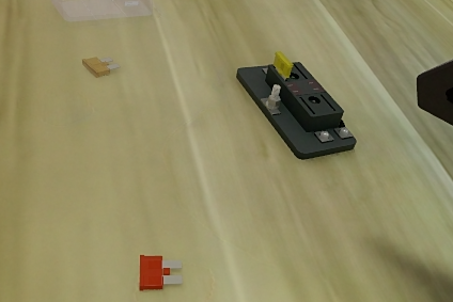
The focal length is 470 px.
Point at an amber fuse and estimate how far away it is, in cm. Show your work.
Location: (100, 65)
Edges: (86, 68), (117, 63)
Span in the image = sqrt((117 - 86)^2 + (68 - 63)^2) = 31 px
True span ≈ 2.0 cm
Depth = focal length * true span / span in the image = 470 * 2.0 / 31 = 30.3 cm
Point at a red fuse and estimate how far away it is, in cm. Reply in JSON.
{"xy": [147, 273], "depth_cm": 21.7}
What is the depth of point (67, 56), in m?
0.322
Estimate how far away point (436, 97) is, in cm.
20.0
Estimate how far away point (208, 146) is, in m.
0.292
